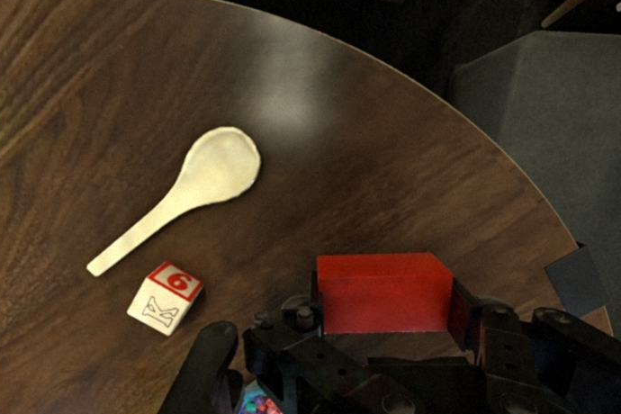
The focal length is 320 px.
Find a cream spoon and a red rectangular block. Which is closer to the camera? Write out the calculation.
Cream spoon: at (237, 158), depth ≈ 19.3 cm
Red rectangular block: at (375, 295), depth ≈ 14.6 cm
Compare the depths: 14.6 < 19.3
Closer: red rectangular block
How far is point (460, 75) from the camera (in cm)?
90.6
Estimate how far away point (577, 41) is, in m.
0.62
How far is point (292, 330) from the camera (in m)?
0.12
